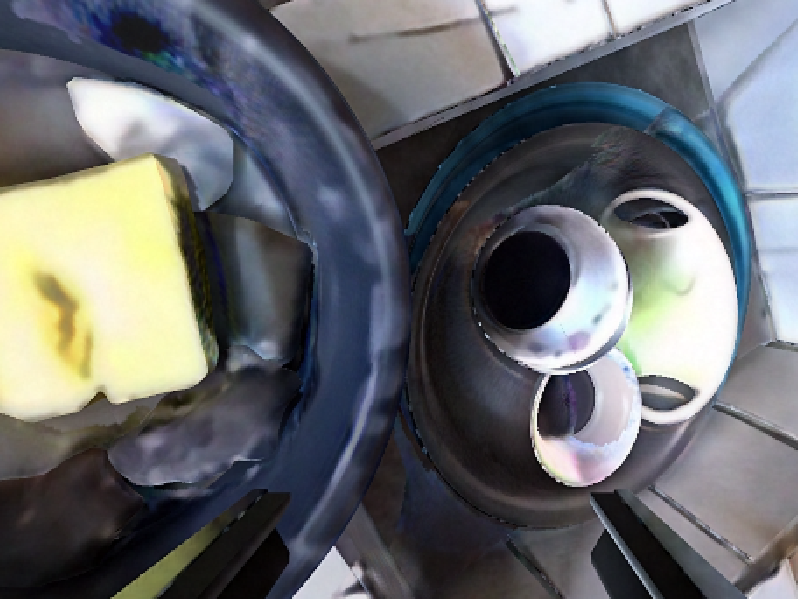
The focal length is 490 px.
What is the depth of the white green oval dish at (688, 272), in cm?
52.2
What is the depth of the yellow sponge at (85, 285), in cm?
17.6
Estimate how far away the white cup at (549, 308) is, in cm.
45.4
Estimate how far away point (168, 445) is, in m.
0.183
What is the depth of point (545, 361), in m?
0.454
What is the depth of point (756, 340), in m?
0.670
